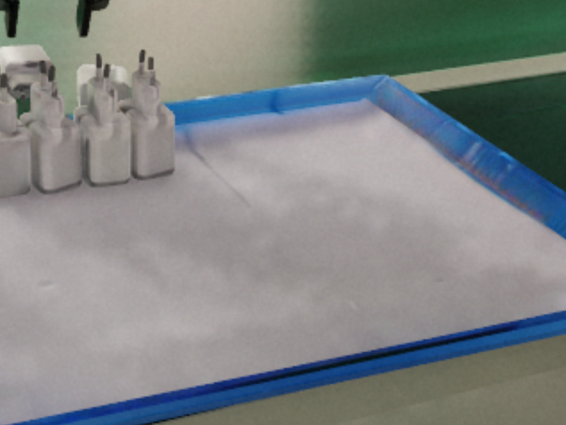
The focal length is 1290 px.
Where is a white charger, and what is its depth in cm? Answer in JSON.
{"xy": [161, 141], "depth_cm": 85.8}
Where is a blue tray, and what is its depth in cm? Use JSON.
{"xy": [538, 197], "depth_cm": 83.1}
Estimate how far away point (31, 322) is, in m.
0.701
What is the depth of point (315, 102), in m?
0.976
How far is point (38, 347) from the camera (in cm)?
67.8
